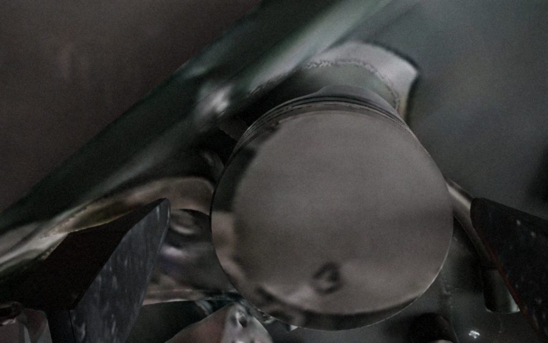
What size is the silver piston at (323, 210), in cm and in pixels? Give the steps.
Physical span ≈ 6.4 cm
Opposite edges: (257, 119), (398, 312)
Apparent span = √((398 − 257)² + (312 − 119)²) = 239 px
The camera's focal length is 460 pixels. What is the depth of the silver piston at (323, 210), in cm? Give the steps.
Distance from the camera = focal length × physical span ÷ apparent span = 460 × 6.4 ÷ 239 = 12.3 cm
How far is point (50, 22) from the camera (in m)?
0.184
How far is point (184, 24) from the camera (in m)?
0.180
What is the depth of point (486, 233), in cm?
11.8
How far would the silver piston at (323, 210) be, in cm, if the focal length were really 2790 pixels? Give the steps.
Distance from the camera = focal length × physical span ÷ apparent span = 2790 × 6.4 ÷ 239 = 74.7 cm
